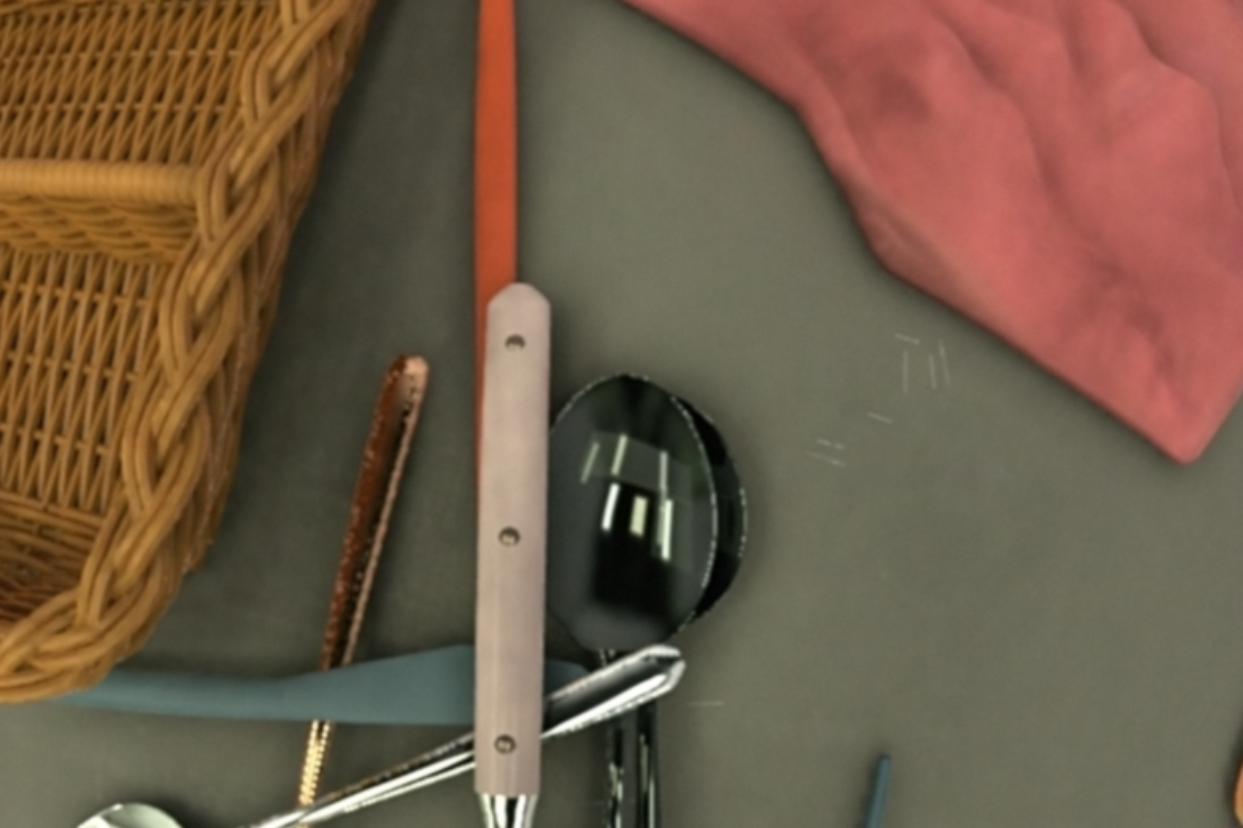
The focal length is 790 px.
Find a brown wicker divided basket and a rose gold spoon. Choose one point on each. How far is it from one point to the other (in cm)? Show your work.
Brown wicker divided basket: pixel (15, 218), depth: about 15.9 cm
Rose gold spoon: pixel (337, 651), depth: about 16.2 cm
Difference across the image: about 13.5 cm
Depth difference = 16.2 - 15.9 = 0.3 cm
Straight-line distance = sqrt(difference across the image^2 + depth difference^2) = sqrt(13.5^2 + 0.3^2) = 13.5 cm
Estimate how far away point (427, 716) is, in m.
0.15
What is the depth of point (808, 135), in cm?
19.0
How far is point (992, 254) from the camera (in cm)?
16.5
